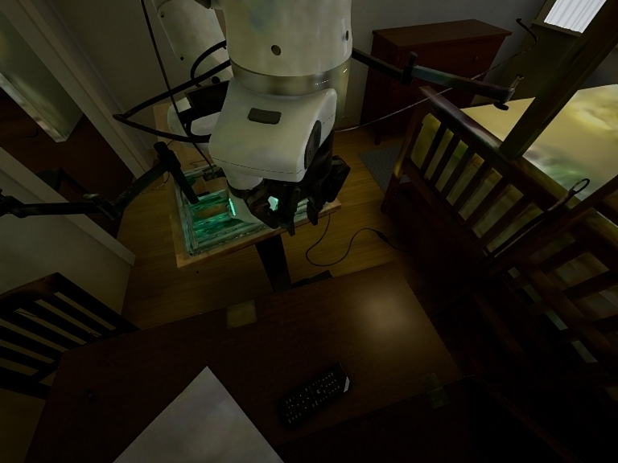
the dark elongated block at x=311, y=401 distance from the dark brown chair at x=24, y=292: 860 mm
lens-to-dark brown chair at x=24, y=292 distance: 656 mm
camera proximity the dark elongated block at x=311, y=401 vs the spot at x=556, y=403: the dark elongated block at x=311, y=401
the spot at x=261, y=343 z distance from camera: 598 mm
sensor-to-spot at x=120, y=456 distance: 469 mm
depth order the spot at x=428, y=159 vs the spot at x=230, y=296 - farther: the spot at x=230, y=296
